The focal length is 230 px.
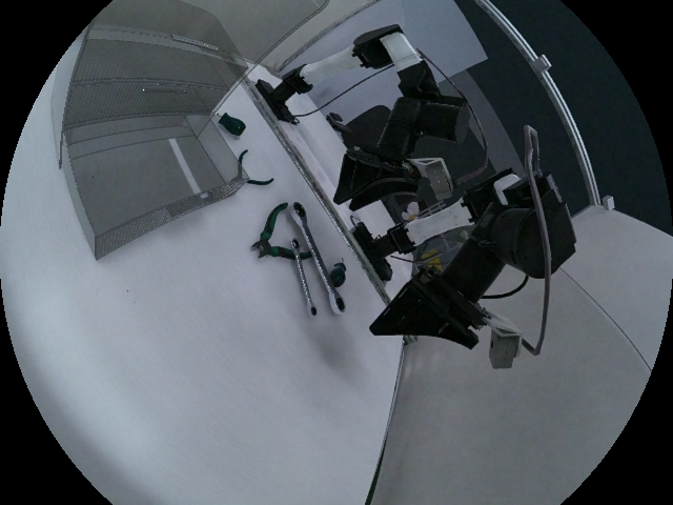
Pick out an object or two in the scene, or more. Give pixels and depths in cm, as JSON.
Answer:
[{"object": "small silver ratchet wrench", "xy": [300, 265], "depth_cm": 39.8}, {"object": "large silver ratchet wrench", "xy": [293, 209], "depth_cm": 43.9}, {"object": "green screwdriver", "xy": [238, 129], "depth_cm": 39.9}, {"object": "green handled cutting pliers", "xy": [283, 251], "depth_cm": 38.1}]

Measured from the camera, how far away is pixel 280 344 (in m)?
0.31

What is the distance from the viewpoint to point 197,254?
26.2 cm

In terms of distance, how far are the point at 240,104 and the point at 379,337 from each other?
0.70 meters

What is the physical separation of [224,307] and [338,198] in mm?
226

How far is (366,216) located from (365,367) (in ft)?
1.84

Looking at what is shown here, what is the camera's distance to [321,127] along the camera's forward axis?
3.092ft

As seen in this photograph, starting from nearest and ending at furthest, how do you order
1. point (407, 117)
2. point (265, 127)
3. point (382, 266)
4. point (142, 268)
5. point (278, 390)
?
point (142, 268) → point (278, 390) → point (407, 117) → point (265, 127) → point (382, 266)

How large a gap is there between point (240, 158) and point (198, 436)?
0.44m

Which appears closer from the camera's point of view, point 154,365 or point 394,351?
point 154,365

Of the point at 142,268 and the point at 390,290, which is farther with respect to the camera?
the point at 390,290

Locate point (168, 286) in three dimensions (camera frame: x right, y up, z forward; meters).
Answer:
(-0.189, -0.038, 0.212)

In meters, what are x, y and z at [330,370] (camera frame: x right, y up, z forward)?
(-0.010, -0.203, 0.363)

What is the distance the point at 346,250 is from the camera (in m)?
0.61

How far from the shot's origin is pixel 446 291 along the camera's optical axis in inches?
8.56

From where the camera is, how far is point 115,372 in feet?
0.40

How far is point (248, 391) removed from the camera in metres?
0.23

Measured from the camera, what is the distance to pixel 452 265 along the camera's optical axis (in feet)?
0.77
